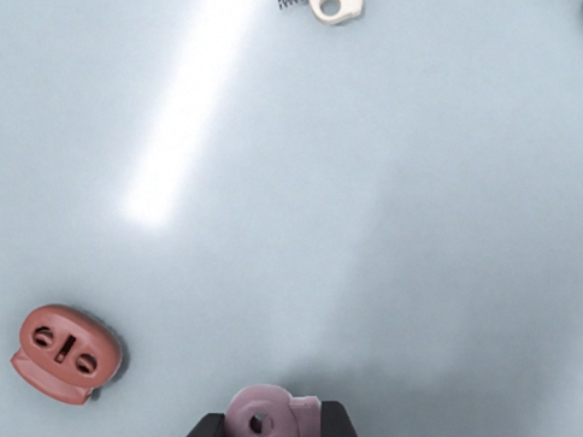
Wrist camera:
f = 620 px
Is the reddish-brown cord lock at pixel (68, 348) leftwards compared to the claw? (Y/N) Y
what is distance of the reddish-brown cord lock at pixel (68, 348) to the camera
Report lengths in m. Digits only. 0.123
